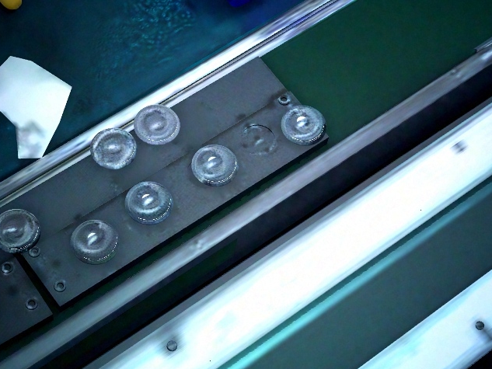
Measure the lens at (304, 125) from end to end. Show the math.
Real size ≈ 3.8 cm
Opposite edges: (281, 125), (326, 125)
Size in the image = 326 − 281 = 45 px
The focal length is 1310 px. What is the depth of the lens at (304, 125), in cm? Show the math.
Distance = focal length × real size / size in the image = 1310 × 3.8 / 45 = 110.6 cm
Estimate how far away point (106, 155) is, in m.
1.064
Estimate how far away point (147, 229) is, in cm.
104.4
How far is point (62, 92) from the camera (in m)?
1.109
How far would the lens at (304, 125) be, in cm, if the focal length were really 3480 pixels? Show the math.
Distance = focal length × real size / size in the image = 3480 × 3.8 / 45 = 293.9 cm
